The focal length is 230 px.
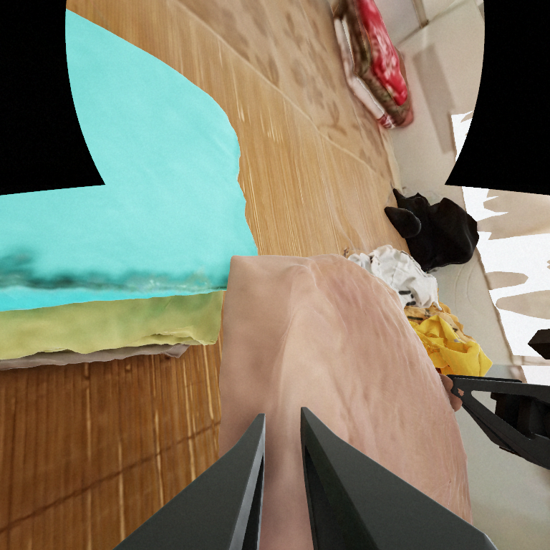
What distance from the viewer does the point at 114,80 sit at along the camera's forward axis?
197 mm

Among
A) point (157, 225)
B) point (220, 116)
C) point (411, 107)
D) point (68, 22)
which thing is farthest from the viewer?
point (411, 107)

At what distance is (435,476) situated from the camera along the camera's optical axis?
0.160 m

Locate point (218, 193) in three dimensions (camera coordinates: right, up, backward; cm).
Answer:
(-5.2, 7.6, -21.6)

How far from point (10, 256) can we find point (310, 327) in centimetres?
15.2

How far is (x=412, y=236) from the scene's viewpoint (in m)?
1.065

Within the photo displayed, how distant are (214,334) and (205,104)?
0.839ft

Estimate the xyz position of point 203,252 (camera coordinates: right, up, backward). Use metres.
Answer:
(-0.052, 0.017, -0.172)

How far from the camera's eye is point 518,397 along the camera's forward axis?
0.237 metres

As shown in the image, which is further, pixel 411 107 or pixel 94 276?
pixel 411 107

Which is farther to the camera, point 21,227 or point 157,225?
point 157,225

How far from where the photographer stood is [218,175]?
0.743ft

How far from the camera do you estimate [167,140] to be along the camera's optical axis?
8.08 inches

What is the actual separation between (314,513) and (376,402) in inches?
3.78

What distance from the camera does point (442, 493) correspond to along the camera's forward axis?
161mm

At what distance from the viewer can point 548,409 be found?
8.18 inches

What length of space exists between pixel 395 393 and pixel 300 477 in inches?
4.04
